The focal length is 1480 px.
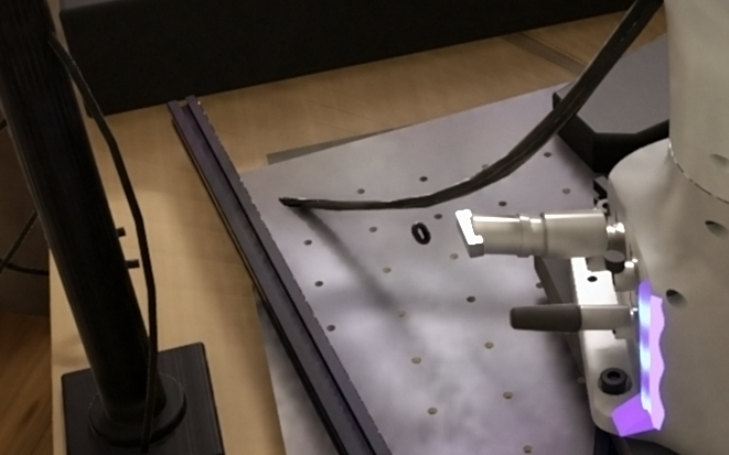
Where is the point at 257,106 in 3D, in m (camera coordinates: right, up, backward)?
(-0.076, 0.086, -1.053)

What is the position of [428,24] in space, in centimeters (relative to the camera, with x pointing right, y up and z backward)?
(4.5, 14.3, -105.3)

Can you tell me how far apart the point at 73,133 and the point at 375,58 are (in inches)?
16.03

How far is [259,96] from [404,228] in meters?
0.219

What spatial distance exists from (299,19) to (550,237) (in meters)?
0.381

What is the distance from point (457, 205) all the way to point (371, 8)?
0.199 metres

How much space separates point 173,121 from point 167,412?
0.859ft

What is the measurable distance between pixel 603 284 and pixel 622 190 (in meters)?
0.064

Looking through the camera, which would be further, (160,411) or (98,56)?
(98,56)

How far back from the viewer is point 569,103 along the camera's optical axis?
655 mm

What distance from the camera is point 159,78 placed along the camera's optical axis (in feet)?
3.404

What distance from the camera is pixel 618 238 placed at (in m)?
0.716

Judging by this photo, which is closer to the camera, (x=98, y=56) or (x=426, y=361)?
(x=426, y=361)

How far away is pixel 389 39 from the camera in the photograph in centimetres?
105.4

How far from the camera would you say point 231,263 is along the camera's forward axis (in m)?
0.918

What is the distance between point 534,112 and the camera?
0.972 meters

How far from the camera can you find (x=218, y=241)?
3.073 feet

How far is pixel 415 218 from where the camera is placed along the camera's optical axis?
0.897 m

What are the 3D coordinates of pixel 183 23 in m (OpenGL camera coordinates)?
(-0.123, 0.139, -1.015)

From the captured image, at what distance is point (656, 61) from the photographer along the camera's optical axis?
3.118 feet
